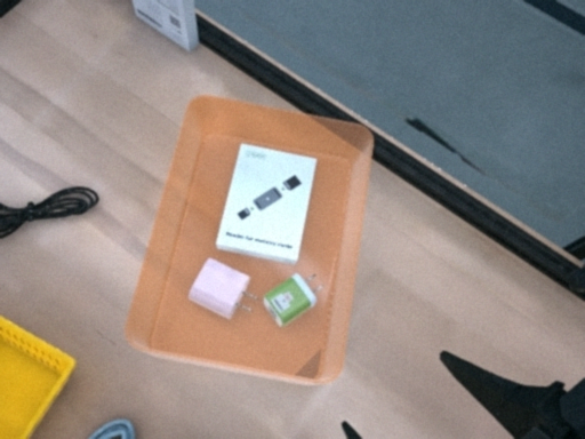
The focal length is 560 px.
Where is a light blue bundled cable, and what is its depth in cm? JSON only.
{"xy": [119, 429], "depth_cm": 50.0}
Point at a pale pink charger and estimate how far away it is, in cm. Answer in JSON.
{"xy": [230, 285], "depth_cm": 52.7}
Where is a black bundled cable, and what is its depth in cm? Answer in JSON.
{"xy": [8, 224], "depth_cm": 54.8}
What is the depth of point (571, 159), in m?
1.576
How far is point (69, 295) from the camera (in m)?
0.543
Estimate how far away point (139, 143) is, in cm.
60.6
